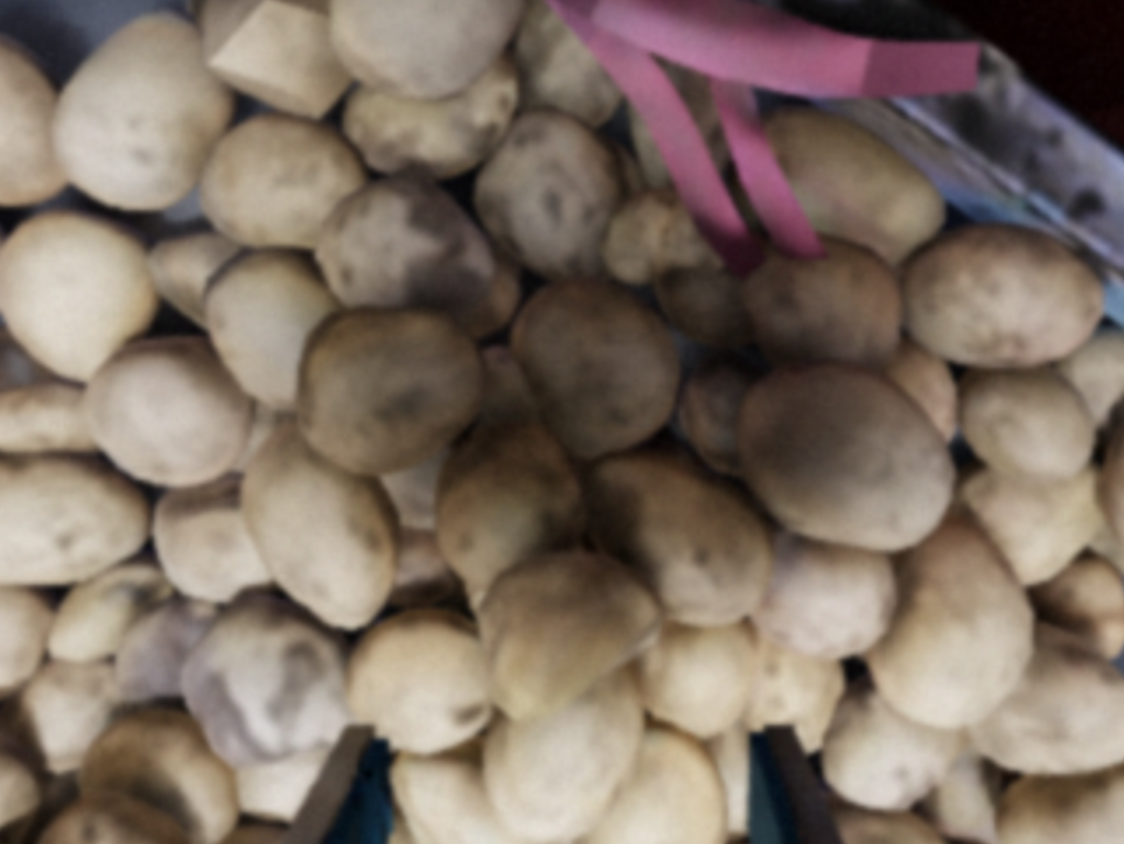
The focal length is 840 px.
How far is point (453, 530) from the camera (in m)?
0.22
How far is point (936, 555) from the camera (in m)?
0.25
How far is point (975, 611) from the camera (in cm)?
24.0
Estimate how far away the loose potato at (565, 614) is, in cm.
20.2
